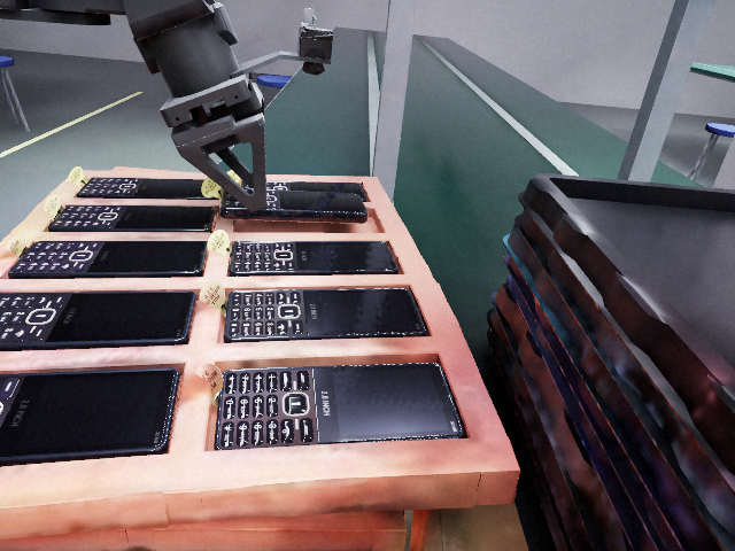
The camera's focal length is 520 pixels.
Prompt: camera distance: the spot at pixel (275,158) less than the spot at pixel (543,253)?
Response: no

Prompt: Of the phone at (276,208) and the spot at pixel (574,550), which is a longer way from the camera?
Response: the phone at (276,208)

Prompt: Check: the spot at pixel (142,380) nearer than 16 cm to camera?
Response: no

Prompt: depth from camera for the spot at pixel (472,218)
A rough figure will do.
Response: about 88 cm

